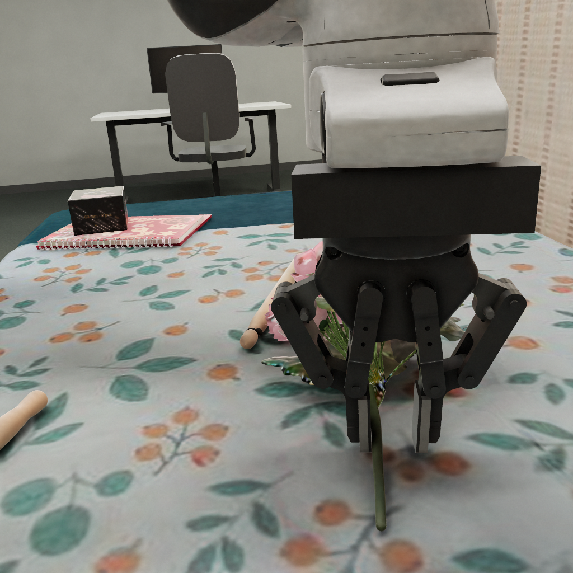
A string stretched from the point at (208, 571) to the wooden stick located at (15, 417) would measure 0.186 m.
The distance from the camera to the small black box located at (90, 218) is 0.839 m.
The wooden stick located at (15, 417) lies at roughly 0.382 m from the camera.
